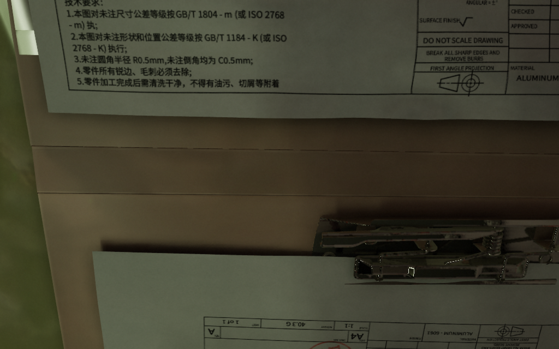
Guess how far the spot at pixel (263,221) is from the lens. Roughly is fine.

I'd estimate 18 centimetres.

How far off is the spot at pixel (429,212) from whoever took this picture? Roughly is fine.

18 centimetres.

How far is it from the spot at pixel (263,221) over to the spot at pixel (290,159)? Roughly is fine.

The distance is about 3 centimetres.

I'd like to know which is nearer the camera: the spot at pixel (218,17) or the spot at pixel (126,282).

That's the spot at pixel (218,17).

